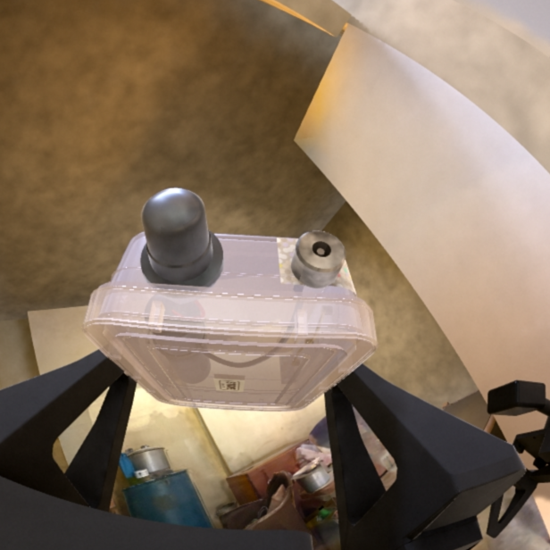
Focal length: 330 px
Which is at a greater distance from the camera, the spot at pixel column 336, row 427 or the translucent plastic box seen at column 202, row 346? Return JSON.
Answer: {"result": "spot at pixel column 336, row 427"}
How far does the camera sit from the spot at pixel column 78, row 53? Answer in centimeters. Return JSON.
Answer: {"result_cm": 121.1}
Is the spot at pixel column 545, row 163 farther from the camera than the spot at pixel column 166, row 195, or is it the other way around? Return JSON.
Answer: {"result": "spot at pixel column 545, row 163"}
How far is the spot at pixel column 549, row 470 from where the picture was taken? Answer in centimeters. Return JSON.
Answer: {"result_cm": 20.0}
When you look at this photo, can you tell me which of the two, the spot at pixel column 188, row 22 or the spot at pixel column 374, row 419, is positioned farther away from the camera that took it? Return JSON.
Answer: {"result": "spot at pixel column 188, row 22"}
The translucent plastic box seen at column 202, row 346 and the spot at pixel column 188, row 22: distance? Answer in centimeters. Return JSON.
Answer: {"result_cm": 199.4}
